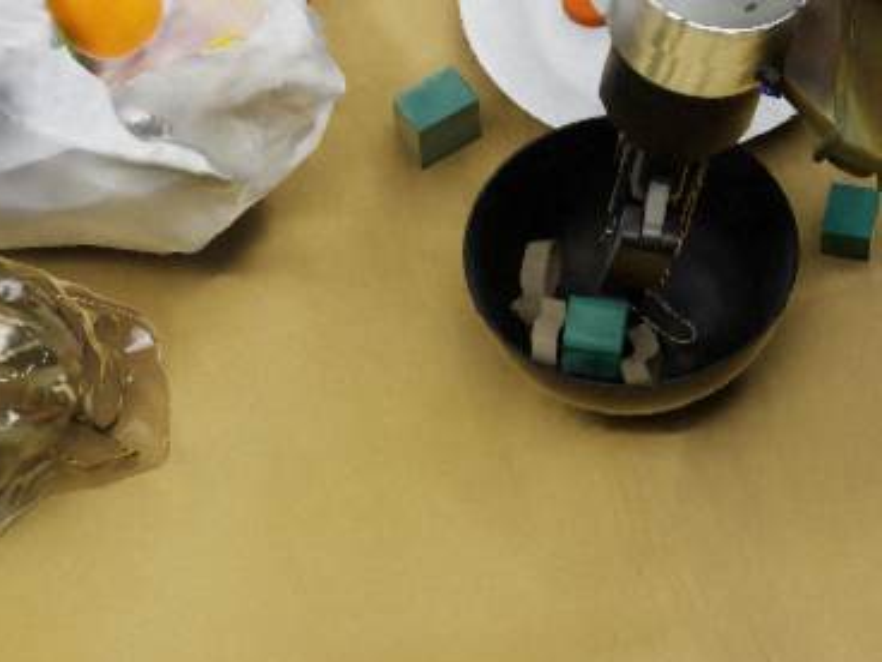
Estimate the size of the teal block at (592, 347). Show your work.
Actual size: about 4.0 cm
Edge pixels: (589, 376), (598, 299)
Size in the image = sqrt((598 - 589)^2 + (376 - 299)^2) = 78 px
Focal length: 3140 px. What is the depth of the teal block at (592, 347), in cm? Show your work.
Depth = focal length * actual size / size in the image = 3140 * 4.0 / 78 = 161.0 cm
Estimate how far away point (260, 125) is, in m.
1.587
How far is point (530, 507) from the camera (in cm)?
160.5
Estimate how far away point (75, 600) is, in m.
1.599
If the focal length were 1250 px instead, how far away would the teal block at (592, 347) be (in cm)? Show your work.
Depth = focal length * actual size / size in the image = 1250 * 4.0 / 78 = 64.1 cm
